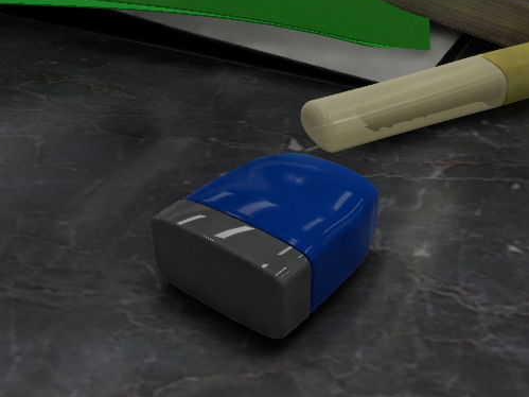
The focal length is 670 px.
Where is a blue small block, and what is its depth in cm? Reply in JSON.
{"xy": [274, 199], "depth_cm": 17.2}
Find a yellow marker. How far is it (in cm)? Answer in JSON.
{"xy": [355, 127], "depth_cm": 22.7}
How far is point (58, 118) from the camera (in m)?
0.26
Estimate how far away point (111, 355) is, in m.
0.16
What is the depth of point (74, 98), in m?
0.27
